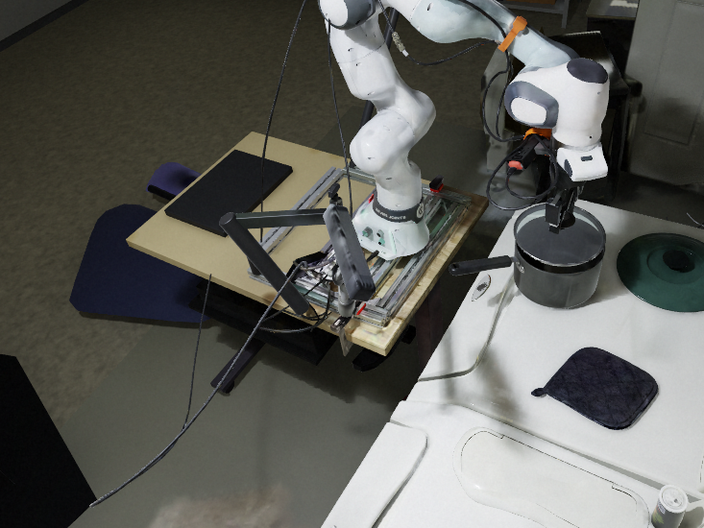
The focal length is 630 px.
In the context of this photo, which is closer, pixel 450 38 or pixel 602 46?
pixel 450 38

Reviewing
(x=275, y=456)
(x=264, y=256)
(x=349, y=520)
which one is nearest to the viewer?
(x=349, y=520)

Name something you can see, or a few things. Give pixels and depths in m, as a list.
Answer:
- black pot holder [621,395]: 1.187 m
- white washing machine [357,495]: 1.183 m
- green pot lid [695,268]: 1.375 m
- glass pot lid [583,232]: 1.289 m

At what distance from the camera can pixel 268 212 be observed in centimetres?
119.2

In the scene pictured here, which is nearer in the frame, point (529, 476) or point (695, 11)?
point (529, 476)

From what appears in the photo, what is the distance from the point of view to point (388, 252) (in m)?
1.637

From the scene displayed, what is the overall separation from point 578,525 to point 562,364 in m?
0.333

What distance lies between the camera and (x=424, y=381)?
1.360m

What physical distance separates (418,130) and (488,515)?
0.814 metres

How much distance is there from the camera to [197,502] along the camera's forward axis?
212.2 centimetres

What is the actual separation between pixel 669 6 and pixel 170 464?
2.422m

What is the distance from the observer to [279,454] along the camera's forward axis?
220.4 centimetres

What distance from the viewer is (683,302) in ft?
4.329

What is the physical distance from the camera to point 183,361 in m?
2.544

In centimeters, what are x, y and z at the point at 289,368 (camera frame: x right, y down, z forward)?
(-23.9, 40.0, 245.5)

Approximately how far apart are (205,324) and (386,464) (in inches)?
63.38

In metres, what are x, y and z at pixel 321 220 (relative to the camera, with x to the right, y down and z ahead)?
(-0.057, -0.081, 1.186)

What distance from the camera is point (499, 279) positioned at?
58.63 inches
